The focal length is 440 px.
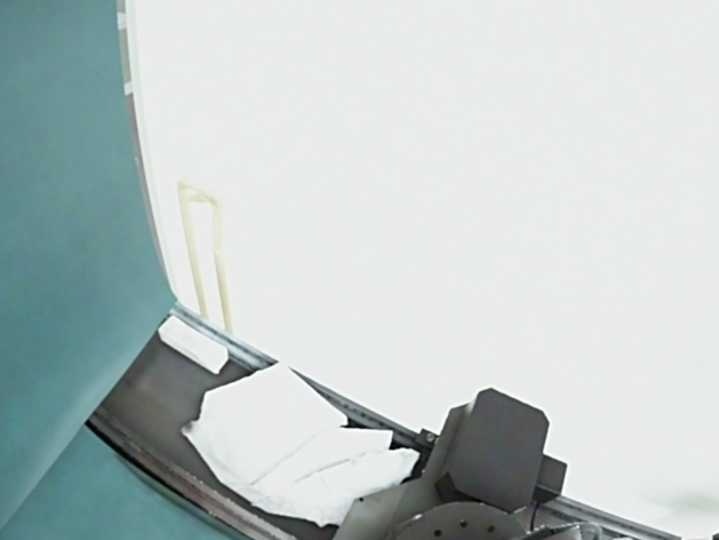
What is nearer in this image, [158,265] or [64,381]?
[64,381]

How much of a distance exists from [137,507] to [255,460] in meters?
0.128

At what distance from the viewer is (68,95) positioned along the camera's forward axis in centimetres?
25.9

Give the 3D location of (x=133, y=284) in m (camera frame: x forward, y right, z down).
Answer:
(0.425, -0.242, 0.015)

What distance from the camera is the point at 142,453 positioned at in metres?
0.367

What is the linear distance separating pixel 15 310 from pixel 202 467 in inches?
9.06

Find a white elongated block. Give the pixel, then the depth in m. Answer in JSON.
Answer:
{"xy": [186, 338], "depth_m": 0.457}

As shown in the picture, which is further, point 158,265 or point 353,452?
point 158,265

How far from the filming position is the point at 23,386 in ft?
1.030

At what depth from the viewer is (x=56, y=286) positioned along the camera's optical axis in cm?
32.5

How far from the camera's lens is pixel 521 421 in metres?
0.382

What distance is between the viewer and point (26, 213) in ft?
0.880

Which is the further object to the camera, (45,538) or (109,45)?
(45,538)

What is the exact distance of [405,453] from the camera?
39.6 cm

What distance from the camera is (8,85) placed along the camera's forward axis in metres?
0.207

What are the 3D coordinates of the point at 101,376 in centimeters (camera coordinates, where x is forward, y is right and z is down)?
(39.3, -27.1, 11.0)

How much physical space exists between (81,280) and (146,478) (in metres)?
0.195

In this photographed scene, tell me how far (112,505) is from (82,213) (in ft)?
0.884
